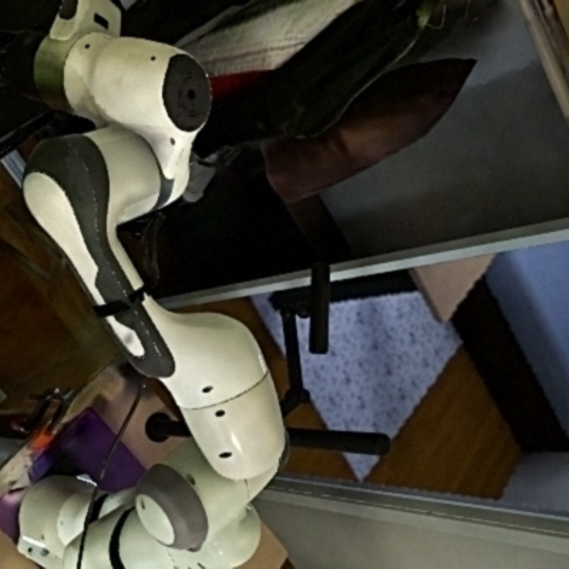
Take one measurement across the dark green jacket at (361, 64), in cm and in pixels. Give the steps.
Real span ≈ 9.3 cm
Edge pixels: (347, 49), (376, 79)
Span in the image = √((376 - 347)² + (79 - 49)²) = 42 px
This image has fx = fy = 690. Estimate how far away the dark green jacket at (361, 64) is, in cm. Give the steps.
Distance from the camera = focal length · real span / span in the image = 690 · 9.3 / 42 = 152.8 cm
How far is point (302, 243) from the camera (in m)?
2.498
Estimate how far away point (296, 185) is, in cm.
197.7
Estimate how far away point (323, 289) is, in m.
1.325
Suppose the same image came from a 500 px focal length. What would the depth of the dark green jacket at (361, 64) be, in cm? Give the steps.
Distance from the camera = focal length · real span / span in the image = 500 · 9.3 / 42 = 110.7 cm
